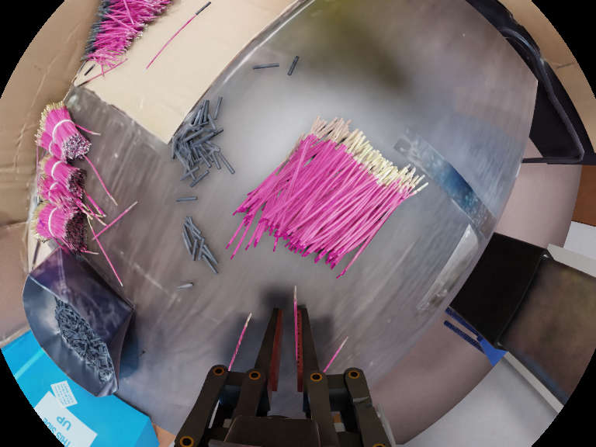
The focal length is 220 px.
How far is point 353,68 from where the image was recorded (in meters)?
0.150

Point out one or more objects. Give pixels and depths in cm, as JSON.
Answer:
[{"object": "thin pink rod", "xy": [321, 185], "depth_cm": 14.3}, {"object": "loose dark gray sleeves", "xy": [193, 114], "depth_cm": 15.2}, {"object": "dark blue container", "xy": [67, 285], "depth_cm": 12.9}]

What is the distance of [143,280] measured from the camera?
18.5 centimetres

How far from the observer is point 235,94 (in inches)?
6.11

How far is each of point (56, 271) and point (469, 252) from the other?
428 millimetres

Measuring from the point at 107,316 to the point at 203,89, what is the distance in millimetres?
232

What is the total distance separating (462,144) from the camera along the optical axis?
159mm

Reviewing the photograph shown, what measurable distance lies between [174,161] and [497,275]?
1.429 feet

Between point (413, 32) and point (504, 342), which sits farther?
point (504, 342)

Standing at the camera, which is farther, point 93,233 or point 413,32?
point 93,233

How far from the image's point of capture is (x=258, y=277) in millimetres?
182

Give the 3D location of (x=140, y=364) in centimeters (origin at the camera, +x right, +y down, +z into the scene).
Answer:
(-21.9, 19.5, 20.9)

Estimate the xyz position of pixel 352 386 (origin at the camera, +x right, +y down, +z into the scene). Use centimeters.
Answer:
(2.7, 7.9, 8.6)

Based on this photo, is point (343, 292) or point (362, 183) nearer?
point (362, 183)

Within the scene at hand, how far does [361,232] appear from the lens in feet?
0.532

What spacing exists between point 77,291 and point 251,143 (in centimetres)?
22.3

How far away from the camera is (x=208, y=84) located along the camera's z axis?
14.9cm

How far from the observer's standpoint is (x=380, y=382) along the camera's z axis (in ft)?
3.653
